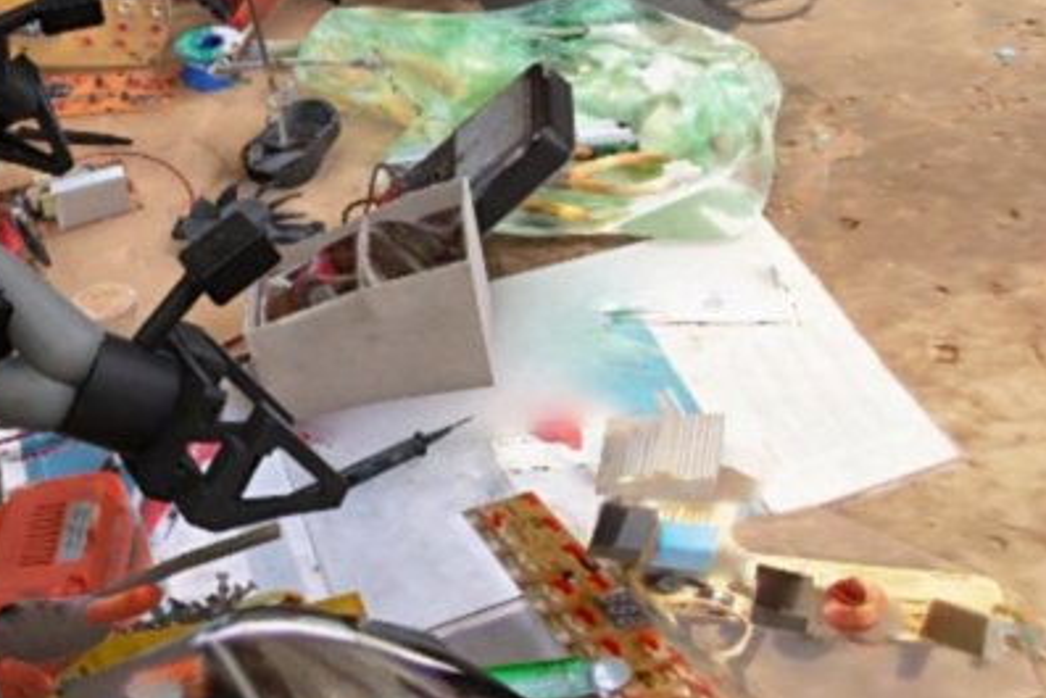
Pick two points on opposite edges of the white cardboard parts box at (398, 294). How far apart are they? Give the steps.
Actual span ≈ 15.9 cm
Edge pixels: (245, 321), (486, 280)
Span in the image = sqrt((486 - 245)^2 + (321 - 280)^2) = 244 px
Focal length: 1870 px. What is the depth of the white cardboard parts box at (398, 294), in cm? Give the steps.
Distance from the camera = focal length * actual span / span in the image = 1870 * 15.9 / 244 = 121.9 cm
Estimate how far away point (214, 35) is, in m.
1.570
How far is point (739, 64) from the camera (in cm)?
148.8
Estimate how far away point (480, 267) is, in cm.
126.5
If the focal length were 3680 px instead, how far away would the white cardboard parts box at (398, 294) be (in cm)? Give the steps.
Distance from the camera = focal length * actual span / span in the image = 3680 * 15.9 / 244 = 239.8 cm
